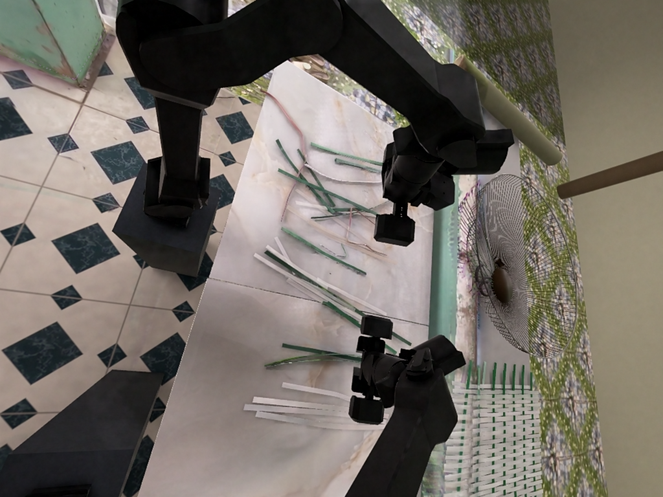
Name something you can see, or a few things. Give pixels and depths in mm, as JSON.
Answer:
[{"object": "woven mat", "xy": [515, 460], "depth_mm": 632}, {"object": "fan guard", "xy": [497, 283], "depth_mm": 709}, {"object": "white strip", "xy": [303, 411], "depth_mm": 517}]

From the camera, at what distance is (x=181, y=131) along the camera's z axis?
24.0 cm

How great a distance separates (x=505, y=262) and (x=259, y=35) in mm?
843

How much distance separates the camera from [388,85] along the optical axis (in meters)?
0.20

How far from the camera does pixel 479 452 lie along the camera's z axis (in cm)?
58.0

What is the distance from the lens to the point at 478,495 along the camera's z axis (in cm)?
55.4

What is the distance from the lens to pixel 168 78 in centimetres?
15.9

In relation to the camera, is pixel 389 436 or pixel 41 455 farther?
pixel 41 455

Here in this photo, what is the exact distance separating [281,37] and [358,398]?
1.655ft

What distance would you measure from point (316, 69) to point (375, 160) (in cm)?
103.5

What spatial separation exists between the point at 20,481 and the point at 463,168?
2.344ft

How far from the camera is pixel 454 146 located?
0.26 metres

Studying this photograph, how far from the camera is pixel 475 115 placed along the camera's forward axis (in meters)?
0.24

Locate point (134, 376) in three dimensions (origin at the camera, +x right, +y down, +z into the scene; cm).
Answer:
(-57.1, 37.3, 73.2)

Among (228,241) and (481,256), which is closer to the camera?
(228,241)

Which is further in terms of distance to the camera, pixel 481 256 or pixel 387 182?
pixel 481 256

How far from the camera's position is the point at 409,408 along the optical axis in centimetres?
28.7

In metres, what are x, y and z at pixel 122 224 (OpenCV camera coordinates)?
(-0.362, -0.042, 0.437)
